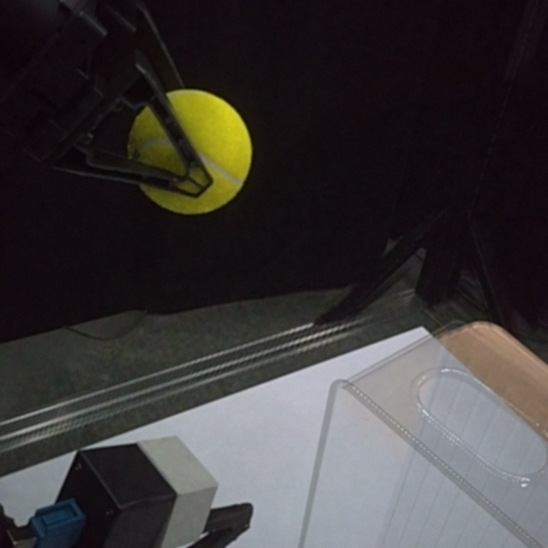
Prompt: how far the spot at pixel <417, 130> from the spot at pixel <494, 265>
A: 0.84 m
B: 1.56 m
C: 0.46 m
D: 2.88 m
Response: C

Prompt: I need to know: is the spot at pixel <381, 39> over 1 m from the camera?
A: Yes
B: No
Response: A

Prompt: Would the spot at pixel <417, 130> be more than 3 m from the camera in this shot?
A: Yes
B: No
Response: B

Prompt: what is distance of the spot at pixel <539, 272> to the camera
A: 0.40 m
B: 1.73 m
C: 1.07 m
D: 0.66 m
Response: B

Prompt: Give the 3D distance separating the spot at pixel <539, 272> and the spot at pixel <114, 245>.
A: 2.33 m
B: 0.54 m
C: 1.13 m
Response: C

